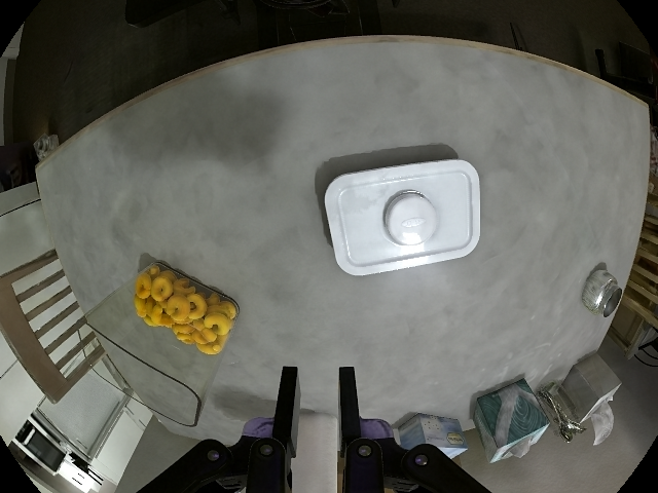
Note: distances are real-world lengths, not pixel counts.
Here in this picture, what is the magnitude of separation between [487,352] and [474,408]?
188 millimetres

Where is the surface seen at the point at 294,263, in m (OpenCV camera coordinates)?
(-0.040, 0.020, 0.303)

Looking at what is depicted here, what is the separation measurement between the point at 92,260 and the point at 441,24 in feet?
4.41

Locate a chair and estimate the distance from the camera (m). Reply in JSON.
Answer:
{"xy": [69, 384], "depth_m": 0.448}

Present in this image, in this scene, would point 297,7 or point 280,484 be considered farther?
point 297,7

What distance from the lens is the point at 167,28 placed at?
2.380 ft

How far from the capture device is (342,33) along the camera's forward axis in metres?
0.66

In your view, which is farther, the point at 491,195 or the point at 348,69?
the point at 491,195

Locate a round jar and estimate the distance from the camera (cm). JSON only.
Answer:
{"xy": [588, 297], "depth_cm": 29.6}

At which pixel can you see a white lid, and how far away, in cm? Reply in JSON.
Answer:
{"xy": [365, 223], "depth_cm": 25.1}

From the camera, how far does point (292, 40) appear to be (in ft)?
2.59

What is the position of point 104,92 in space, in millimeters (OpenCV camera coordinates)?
(-1155, -790, 818)

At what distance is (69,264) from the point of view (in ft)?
1.05

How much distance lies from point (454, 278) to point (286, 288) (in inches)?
8.44

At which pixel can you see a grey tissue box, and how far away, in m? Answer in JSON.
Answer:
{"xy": [591, 383], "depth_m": 0.325}

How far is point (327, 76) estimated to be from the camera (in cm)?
22.5

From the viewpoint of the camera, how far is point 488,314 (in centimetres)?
32.9

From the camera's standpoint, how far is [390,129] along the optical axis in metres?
0.24

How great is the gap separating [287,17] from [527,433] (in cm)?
143.0

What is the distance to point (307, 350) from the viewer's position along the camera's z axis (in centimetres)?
35.5

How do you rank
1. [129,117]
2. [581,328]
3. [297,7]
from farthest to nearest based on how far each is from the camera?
[581,328] > [129,117] > [297,7]

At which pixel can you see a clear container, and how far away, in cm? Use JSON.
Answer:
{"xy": [143, 334], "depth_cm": 19.9}
